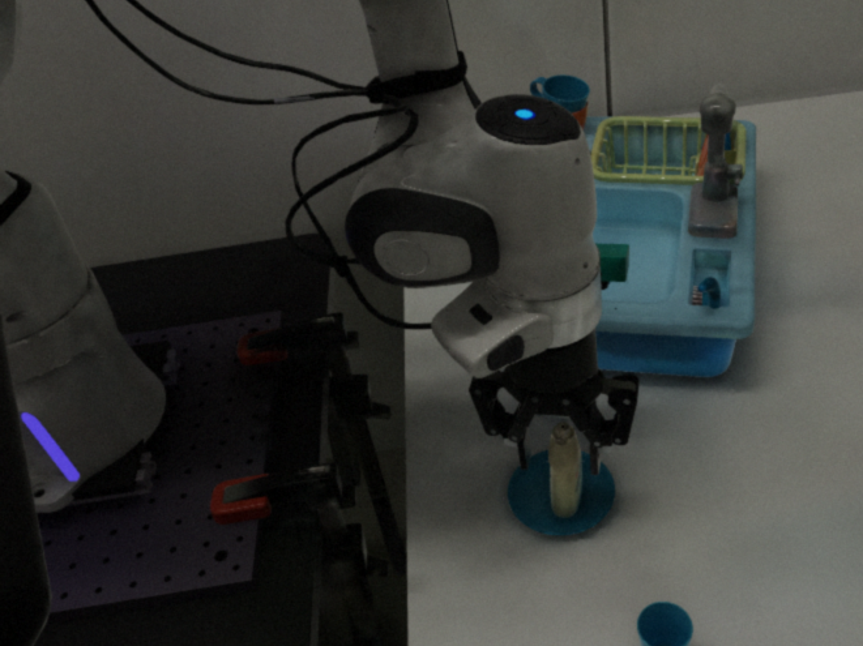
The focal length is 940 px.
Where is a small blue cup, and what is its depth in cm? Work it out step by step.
Pixel: (663, 624)
Edge pixels: (639, 642), (690, 642)
Apparent size = 690 - 639 = 51 px
True size ≈ 3.7 cm
Depth = focal length * true size / apparent size = 940 * 3.7 / 51 = 68.2 cm
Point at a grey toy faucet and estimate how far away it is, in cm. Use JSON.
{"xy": [706, 217], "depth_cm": 100.0}
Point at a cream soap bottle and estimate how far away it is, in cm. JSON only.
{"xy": [565, 436], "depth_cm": 80.8}
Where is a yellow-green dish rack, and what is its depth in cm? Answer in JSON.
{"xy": [602, 125], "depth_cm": 118.6}
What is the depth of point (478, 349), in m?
0.671
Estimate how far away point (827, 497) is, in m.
0.839
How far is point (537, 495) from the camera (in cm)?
86.8
